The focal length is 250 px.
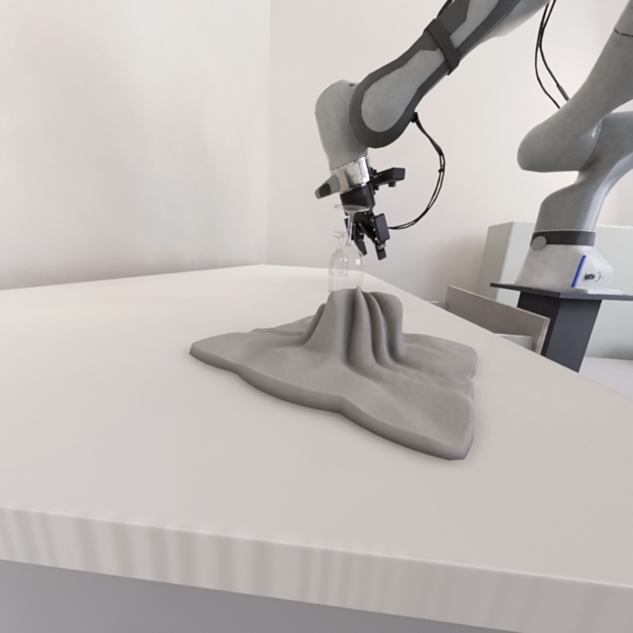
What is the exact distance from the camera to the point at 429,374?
0.12 metres

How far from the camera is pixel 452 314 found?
0.944 ft

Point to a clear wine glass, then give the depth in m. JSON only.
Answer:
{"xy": [343, 259], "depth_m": 0.371}

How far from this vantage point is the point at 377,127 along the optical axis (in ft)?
1.32

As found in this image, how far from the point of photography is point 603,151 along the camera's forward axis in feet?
1.78

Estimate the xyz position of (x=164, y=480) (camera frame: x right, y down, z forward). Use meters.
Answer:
(-0.037, 0.040, 0.062)

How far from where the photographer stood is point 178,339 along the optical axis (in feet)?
0.52

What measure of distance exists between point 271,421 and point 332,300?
0.07 m

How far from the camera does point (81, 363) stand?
0.389 feet

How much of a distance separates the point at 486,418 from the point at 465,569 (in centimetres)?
6.0

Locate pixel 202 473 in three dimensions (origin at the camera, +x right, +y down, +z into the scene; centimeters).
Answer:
(-2.9, 4.0, 6.5)

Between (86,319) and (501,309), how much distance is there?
0.67 metres

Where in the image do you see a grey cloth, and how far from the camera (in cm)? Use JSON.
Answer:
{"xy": [358, 338], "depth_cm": 13.2}

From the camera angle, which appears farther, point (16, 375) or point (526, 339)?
point (526, 339)

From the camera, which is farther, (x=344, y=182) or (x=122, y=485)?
(x=344, y=182)

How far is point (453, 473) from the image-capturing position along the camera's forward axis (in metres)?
0.07

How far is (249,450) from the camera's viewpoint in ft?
0.24

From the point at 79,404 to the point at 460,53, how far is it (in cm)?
55.8

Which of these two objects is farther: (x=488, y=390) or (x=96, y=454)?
(x=488, y=390)
